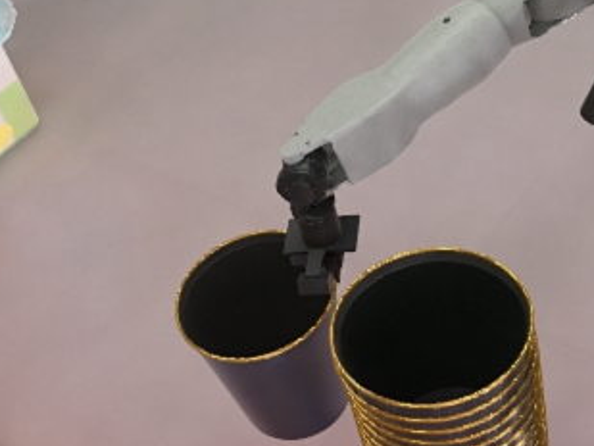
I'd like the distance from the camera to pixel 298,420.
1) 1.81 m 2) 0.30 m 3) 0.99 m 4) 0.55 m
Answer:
1) 1.81 m
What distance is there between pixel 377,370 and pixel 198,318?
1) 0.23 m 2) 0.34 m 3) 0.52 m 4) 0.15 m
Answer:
2) 0.34 m
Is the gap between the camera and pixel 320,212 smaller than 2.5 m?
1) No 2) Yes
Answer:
2) Yes
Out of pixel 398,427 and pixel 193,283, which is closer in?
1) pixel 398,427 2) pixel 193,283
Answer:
1) pixel 398,427
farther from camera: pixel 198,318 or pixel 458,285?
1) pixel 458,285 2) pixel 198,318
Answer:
2) pixel 198,318
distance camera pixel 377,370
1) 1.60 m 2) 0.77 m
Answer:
1) 1.60 m
